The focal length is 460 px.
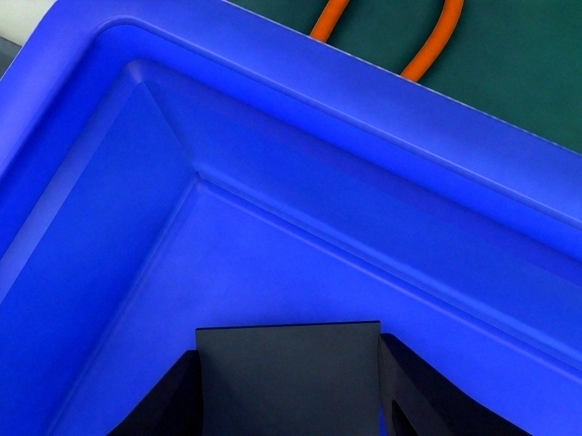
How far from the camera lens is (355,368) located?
0.111 metres

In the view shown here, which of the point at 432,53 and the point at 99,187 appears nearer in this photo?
the point at 99,187

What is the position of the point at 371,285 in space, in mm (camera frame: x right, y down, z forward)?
(24, 20, 138)

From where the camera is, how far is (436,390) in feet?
0.259

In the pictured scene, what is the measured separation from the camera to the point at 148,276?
0.460ft

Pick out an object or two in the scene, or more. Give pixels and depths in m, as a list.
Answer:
- orange pliers [412,72]: 0.147 m

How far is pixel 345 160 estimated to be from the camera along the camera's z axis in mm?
96

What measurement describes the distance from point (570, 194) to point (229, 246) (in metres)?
0.092

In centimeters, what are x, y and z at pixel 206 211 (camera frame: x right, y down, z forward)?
(-2.7, -0.2, 14.5)

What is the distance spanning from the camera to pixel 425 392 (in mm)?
79

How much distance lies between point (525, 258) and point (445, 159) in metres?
0.028

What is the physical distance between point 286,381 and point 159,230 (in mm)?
61

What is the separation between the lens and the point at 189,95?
0.101m

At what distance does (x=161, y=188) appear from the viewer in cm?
13.1

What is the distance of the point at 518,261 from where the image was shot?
3.70 inches

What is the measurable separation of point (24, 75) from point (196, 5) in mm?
36

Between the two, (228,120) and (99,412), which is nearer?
(228,120)

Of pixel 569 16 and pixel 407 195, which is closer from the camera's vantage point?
pixel 407 195
